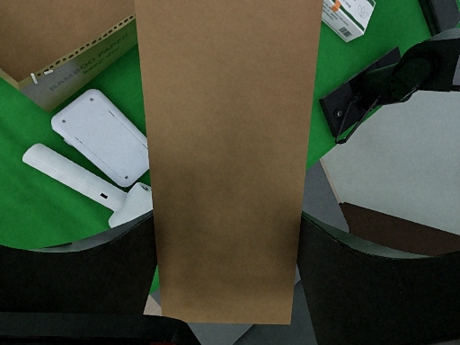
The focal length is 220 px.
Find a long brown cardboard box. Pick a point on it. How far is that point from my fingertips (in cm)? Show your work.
Where the fingertips would meet: at (227, 203), depth ≈ 14.4 cm
Long brown cardboard box: at (216, 267), depth ≈ 12.9 cm
Forward = object depth − fingertip depth = 12.9 − 14.4 = -1.5 cm
Right of the fingertips ≈ -0.7 cm
Down from the fingertips ≈ 3.5 cm
Distance = √(forward² + right² + down²) = √((-1.5)² + (-0.7)² + 3.5²) = 3.9 cm
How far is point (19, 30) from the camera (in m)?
0.227
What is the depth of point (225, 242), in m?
0.125
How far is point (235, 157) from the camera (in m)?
0.112
